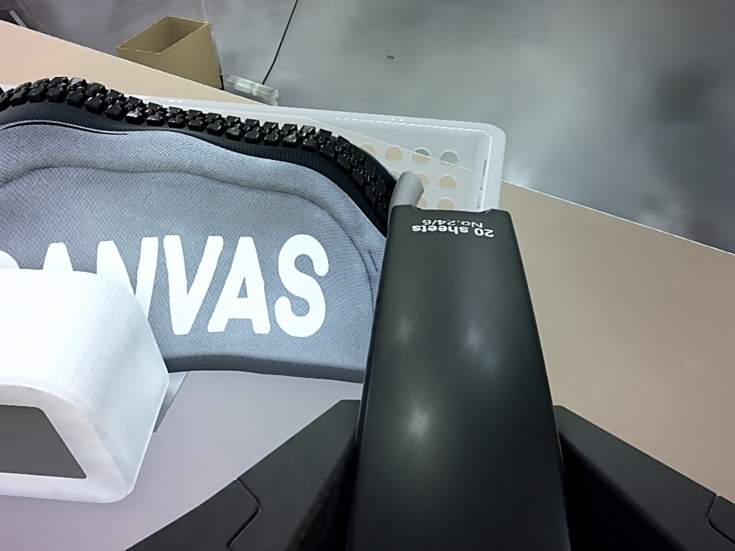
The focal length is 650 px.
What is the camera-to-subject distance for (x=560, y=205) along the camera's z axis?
0.355 meters

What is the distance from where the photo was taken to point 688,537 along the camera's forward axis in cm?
6.2

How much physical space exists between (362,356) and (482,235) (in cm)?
13.4

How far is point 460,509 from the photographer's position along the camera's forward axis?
77 millimetres

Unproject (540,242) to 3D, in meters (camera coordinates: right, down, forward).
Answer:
(0.088, -0.017, 0.334)

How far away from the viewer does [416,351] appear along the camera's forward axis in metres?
0.100

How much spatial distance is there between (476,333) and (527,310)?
13 mm

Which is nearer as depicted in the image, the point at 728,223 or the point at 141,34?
the point at 728,223

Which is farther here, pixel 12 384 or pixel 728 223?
pixel 728 223

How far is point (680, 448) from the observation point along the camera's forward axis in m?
0.247

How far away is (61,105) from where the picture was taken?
24.6 centimetres

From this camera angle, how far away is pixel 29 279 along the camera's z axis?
218 mm

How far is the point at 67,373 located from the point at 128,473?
47 millimetres

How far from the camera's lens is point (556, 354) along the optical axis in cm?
28.1

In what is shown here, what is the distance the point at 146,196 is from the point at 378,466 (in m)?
0.192

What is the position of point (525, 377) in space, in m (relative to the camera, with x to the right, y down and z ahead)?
(0.023, 0.015, 0.096)

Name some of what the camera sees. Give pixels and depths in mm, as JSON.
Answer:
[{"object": "black stapler", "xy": [487, 485], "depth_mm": 79}]

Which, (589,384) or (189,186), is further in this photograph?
(589,384)
